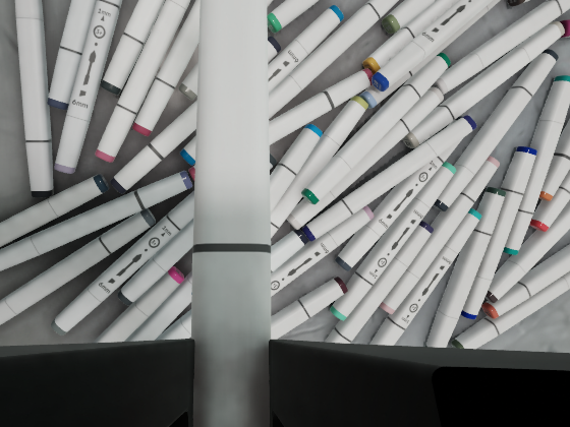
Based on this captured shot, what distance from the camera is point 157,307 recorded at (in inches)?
12.30

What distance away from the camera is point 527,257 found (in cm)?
39.1

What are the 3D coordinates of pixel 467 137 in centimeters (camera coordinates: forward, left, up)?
(36.6, -14.9, 6.3)

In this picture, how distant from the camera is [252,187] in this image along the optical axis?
7.6 cm

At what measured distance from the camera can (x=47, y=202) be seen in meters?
0.275

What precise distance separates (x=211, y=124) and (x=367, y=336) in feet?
1.112

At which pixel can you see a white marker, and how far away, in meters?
(405, 228), 0.352 meters

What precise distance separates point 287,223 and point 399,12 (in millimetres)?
175

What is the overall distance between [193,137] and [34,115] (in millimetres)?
105

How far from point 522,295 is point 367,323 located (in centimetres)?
13.9

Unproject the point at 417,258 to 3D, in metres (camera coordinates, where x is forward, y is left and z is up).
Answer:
(0.363, -0.107, -0.036)

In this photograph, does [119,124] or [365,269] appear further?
[365,269]

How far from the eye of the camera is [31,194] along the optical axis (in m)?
0.283

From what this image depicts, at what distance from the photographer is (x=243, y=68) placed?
0.081 m

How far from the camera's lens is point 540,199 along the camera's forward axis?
1.310 ft

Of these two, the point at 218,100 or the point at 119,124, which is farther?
the point at 119,124

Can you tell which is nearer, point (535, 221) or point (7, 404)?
point (7, 404)

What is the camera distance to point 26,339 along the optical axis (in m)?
0.305
